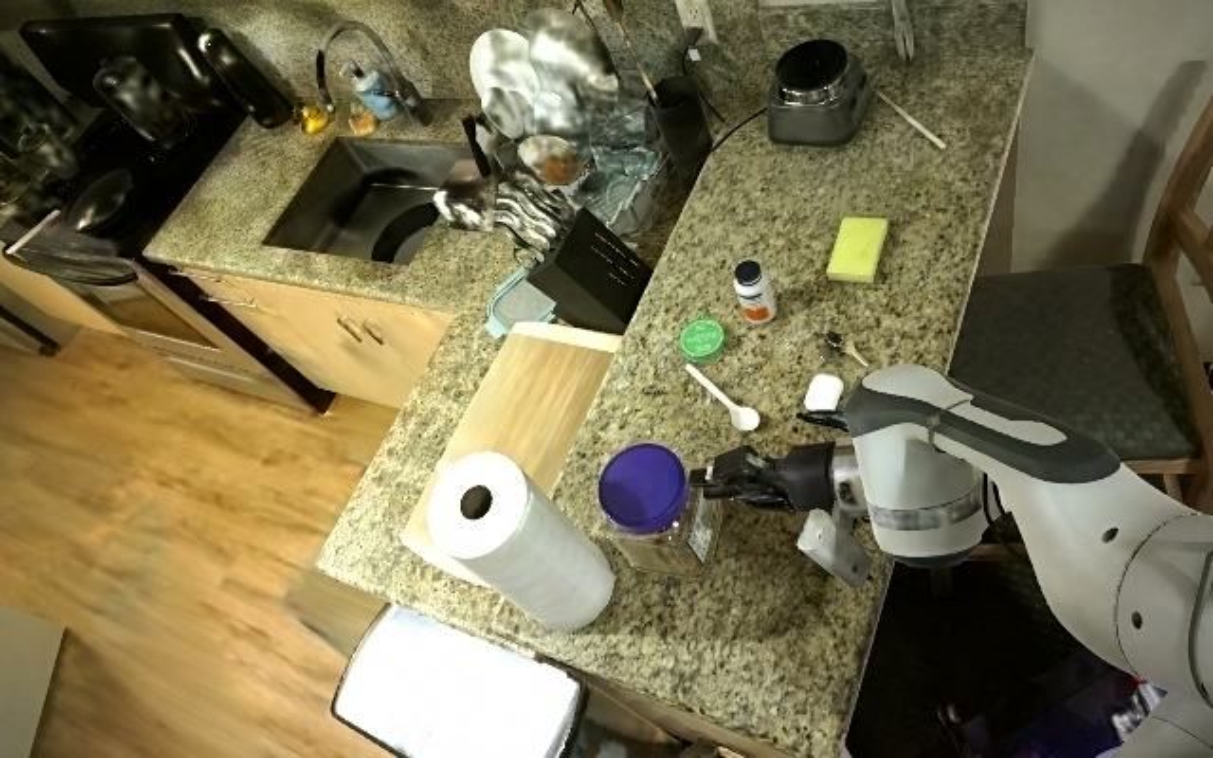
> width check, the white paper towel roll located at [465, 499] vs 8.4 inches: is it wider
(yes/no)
no
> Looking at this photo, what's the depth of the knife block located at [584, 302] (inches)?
58.0
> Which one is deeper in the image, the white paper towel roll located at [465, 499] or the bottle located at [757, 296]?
bottle
